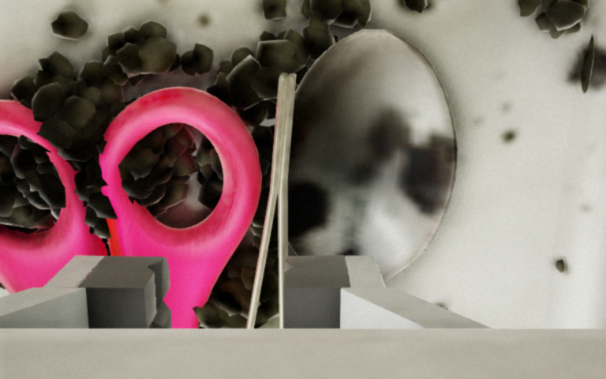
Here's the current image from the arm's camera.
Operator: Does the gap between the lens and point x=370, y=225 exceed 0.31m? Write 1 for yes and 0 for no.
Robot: 0
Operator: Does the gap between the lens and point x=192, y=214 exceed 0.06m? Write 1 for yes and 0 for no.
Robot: 1
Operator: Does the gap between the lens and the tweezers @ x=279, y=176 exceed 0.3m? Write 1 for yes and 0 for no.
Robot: 0
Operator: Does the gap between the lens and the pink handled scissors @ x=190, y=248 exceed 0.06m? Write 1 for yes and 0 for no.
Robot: 1
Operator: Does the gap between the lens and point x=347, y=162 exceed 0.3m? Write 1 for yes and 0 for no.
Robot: 0
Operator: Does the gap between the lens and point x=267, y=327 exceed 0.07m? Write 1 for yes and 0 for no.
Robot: 1
